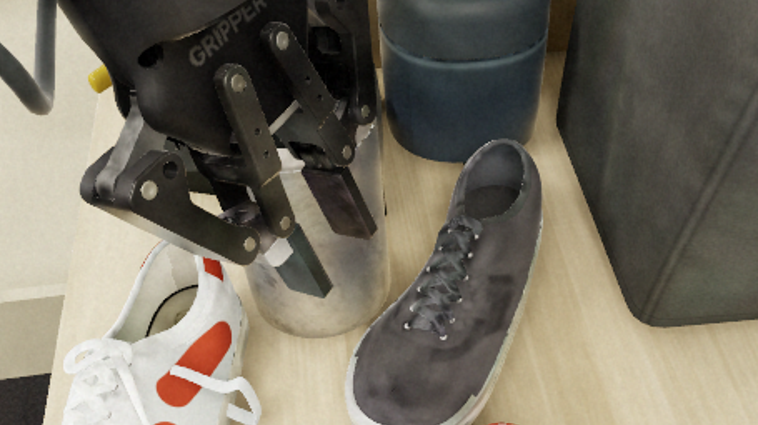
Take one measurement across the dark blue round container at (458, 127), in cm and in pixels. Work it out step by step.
Real size ~ 12.7 cm
Edge pixels: (383, 89), (539, 98)
Apparent size = sqrt((539 - 383)**2 + (98 - 89)**2) = 156 px
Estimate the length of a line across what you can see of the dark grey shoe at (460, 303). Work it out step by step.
Real size ~ 7.9 cm
Edge pixels: (416, 277), (514, 336)
Apparent size = sqrt((514 - 416)**2 + (336 - 277)**2) = 114 px
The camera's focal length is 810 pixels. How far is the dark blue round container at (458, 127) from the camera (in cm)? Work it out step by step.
Distance from the camera = focal length * real size / apparent size = 810 * 12.7 / 156 = 65.9 cm
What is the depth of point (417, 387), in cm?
49.3
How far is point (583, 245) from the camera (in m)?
0.620
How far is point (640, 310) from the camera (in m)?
0.561
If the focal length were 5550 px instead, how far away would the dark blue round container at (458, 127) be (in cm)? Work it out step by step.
Distance from the camera = focal length * real size / apparent size = 5550 * 12.7 / 156 = 451.8 cm
